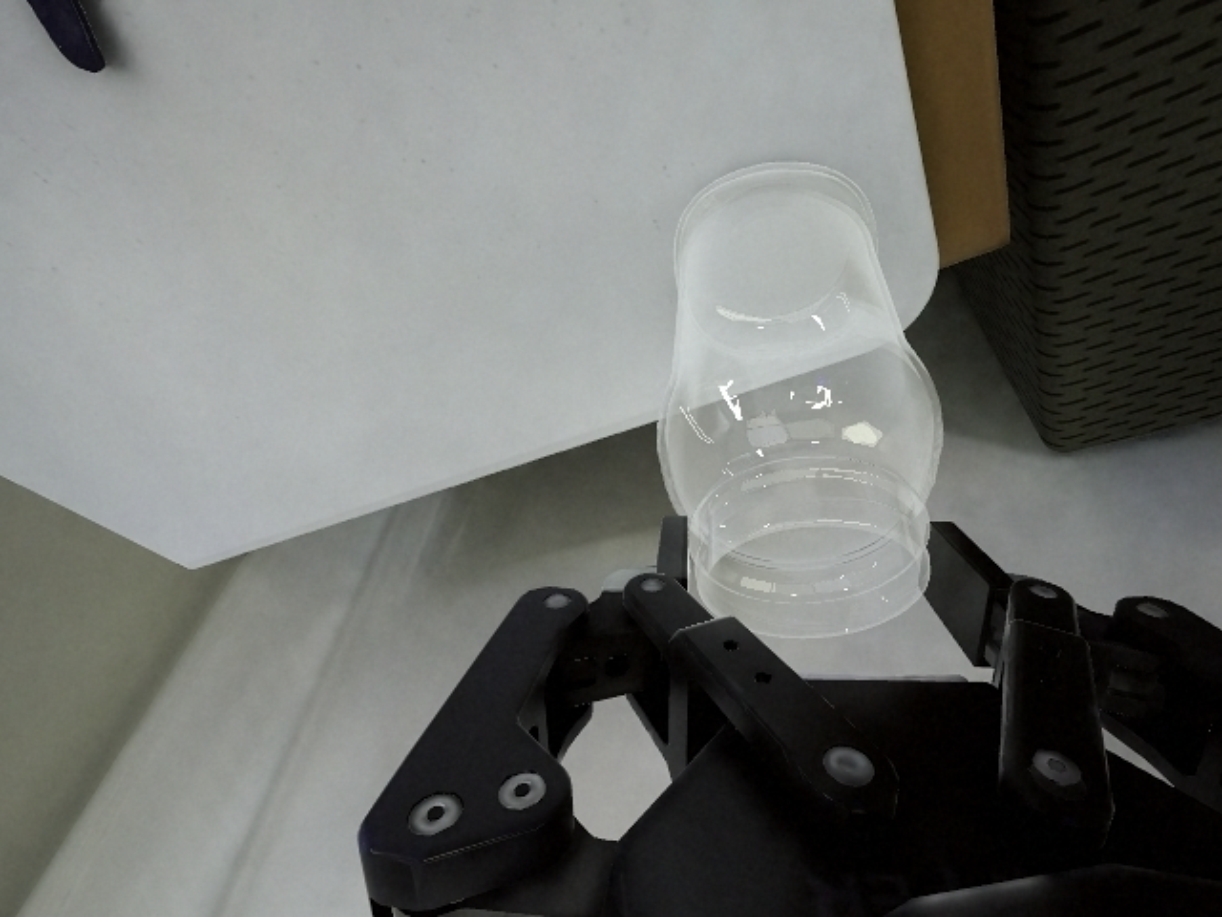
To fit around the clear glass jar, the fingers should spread 7.3 cm.
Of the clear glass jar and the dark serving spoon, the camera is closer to the clear glass jar.
